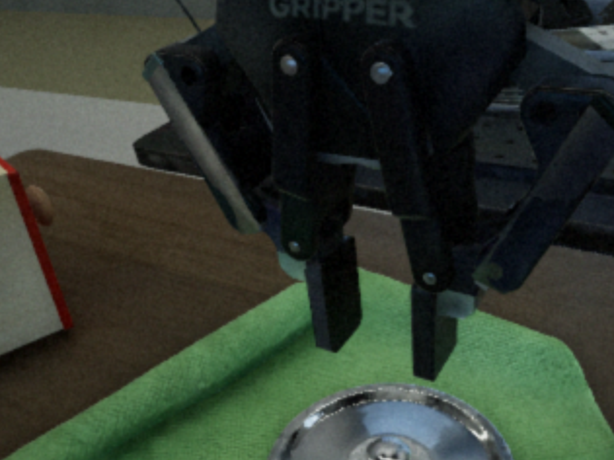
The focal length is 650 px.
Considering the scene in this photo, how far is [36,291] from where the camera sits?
333 millimetres

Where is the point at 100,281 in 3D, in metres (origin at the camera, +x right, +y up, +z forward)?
(-0.120, -0.035, 0.395)

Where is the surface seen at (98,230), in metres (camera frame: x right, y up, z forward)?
(-0.137, -0.006, 0.451)

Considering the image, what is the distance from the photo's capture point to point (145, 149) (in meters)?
0.556

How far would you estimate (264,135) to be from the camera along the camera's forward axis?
21.6 cm

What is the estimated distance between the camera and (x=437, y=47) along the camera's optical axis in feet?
0.489

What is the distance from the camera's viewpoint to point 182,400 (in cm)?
27.7

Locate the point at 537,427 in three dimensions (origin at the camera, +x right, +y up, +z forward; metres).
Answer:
(0.098, -0.084, 0.254)

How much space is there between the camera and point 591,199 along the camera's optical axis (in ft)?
1.317

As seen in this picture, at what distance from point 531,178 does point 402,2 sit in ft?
1.008

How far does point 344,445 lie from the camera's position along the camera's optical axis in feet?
0.825

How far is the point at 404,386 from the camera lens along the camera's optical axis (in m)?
0.277

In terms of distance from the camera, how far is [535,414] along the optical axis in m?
0.260
